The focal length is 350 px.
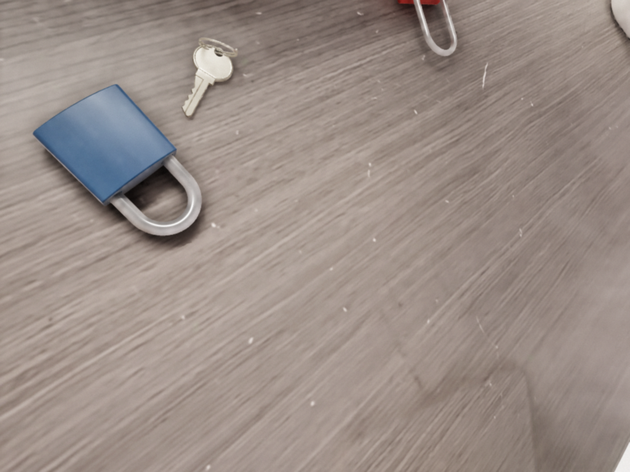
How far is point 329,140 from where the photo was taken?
0.198 m

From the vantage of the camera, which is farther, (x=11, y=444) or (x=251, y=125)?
(x=251, y=125)

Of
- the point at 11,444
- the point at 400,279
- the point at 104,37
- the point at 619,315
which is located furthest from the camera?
the point at 619,315

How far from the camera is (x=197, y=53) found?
0.552ft

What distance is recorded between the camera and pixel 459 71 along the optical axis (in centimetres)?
25.4

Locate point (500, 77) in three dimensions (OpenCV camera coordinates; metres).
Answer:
(0.147, -0.126, 0.274)

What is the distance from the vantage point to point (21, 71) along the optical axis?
13.9cm

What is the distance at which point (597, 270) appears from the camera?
302 mm

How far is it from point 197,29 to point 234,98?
0.037 metres

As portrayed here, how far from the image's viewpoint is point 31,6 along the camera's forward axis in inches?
5.61

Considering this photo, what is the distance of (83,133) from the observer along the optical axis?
13.3cm

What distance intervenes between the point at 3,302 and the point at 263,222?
106 mm

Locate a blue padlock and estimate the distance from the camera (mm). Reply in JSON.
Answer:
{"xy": [99, 155], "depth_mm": 134}

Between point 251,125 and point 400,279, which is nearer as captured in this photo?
point 251,125

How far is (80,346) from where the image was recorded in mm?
137

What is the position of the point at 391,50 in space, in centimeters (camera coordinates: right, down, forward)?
(5.0, -12.2, 22.7)

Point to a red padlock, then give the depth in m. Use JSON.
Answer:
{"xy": [430, 43], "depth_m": 0.227}

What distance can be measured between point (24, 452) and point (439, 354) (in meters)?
0.204

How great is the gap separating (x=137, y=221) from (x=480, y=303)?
21.4 centimetres
